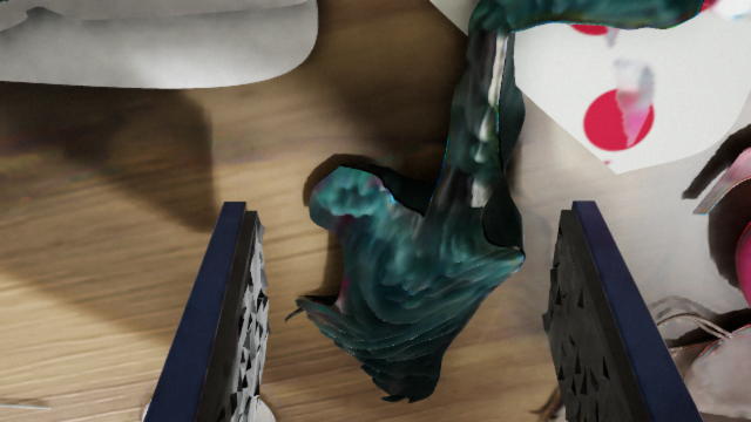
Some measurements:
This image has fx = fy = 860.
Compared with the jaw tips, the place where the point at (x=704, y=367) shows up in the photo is lower.
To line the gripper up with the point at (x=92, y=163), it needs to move 2.3 inches left.
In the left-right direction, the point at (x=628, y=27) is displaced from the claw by 1.4 inches right.
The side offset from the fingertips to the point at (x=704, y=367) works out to 2.5 inches right.
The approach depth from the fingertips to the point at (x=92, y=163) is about 0.8 inches.
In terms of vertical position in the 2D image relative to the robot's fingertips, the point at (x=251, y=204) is further up.
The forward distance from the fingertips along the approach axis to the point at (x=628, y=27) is 0.5 inches.
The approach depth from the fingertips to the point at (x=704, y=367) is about 0.5 inches.
